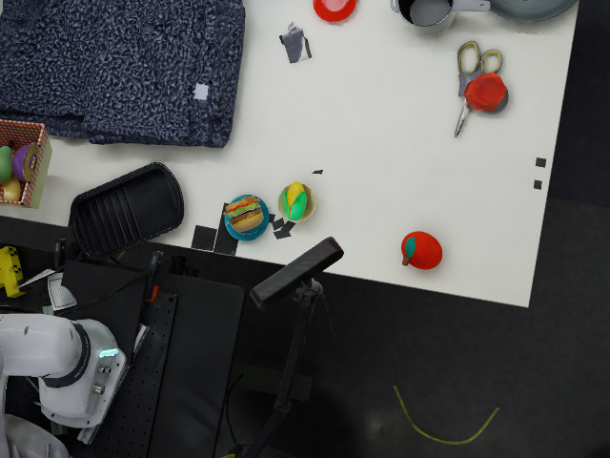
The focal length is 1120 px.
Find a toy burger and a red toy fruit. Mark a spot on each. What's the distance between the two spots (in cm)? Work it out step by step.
Toy burger: pixel (240, 213), depth ≈ 230.2 cm
Red toy fruit: pixel (414, 247), depth ≈ 221.3 cm
Gap in the image plane ≈ 35.3 cm
Depth gap = 230.2 − 221.3 = 8.9 cm
Straight-line distance = √(gap in the image plane² + depth gap²) = √(35.3² + 8.9²) = 36.4 cm
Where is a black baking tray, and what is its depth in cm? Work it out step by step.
Position in the image: (127, 224)
Opposite edges: (73, 234), (180, 188)
Apparent span = √((180 − 73)² + (234 − 188)²) = 116 px
Actual span ≈ 26.0 cm
Depth = focal length × actual span ÷ apparent span = 1120 × 26.0 ÷ 116 = 251.0 cm
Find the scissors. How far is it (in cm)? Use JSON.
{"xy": [471, 76], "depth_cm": 229.4}
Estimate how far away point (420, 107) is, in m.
2.320
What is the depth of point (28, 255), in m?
2.452
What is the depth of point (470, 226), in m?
2.262
